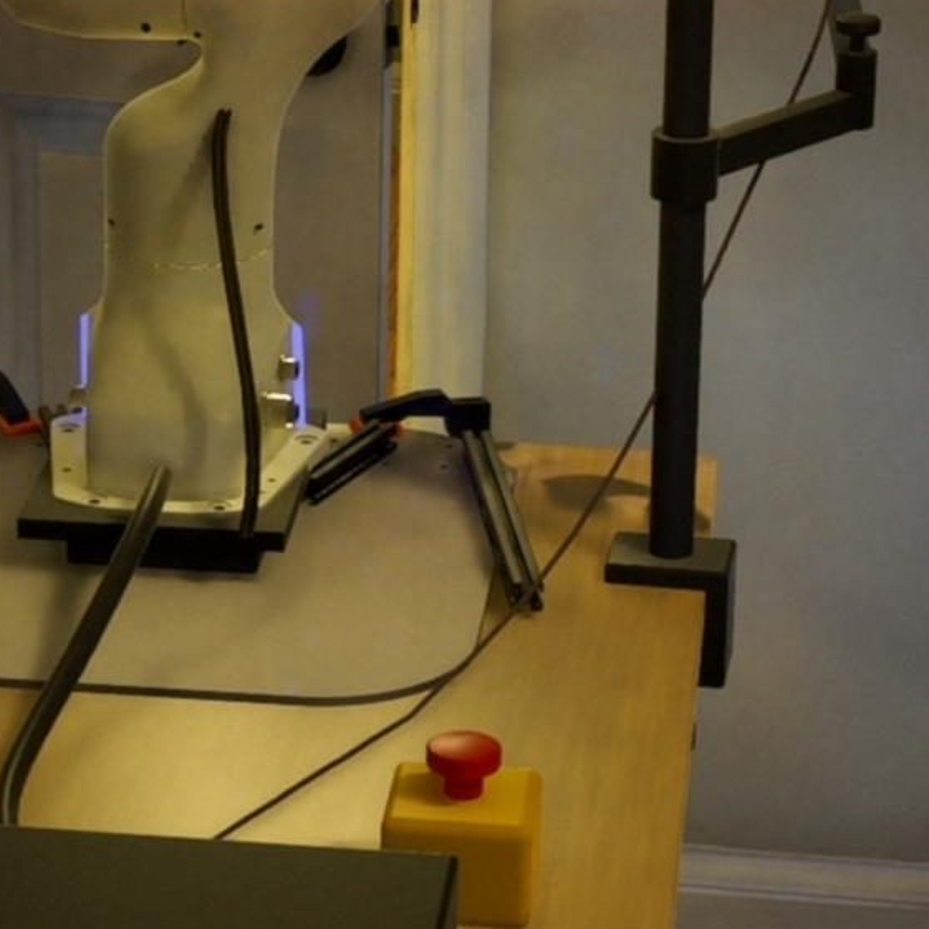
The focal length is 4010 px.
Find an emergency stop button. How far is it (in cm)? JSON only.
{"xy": [492, 812], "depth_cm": 211.0}
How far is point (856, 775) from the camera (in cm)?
363.6
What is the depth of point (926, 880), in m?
3.655
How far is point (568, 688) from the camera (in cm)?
240.7
